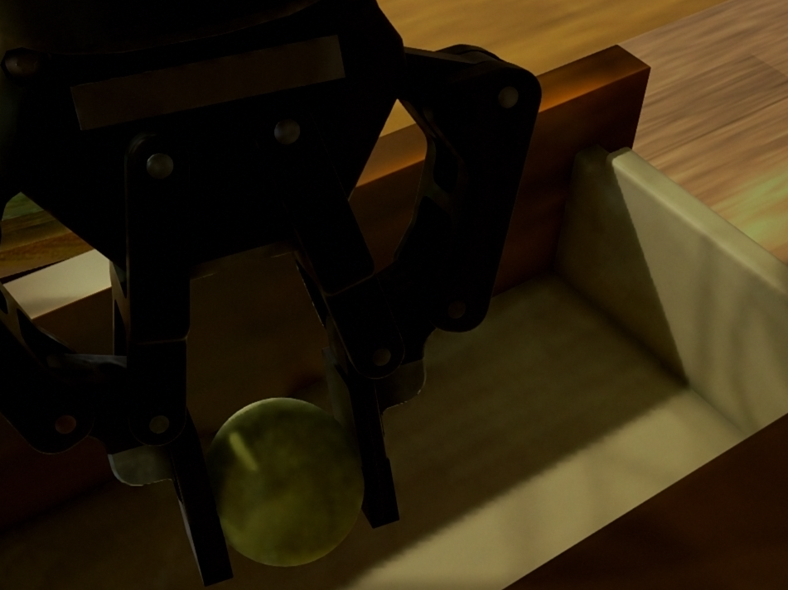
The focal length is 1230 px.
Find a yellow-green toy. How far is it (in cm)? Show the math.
Location: (299, 491)
Opposite edges: (267, 398), (306, 563)
Size in the image = √((306 − 267)² + (563 − 398)²) = 170 px
Actual size ≈ 3.7 cm
Depth = focal length × actual size ÷ size in the image = 1230 × 3.7 ÷ 170 = 26.8 cm
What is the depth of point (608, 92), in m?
0.46
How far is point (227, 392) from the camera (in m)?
0.43
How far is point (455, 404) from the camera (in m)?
0.45
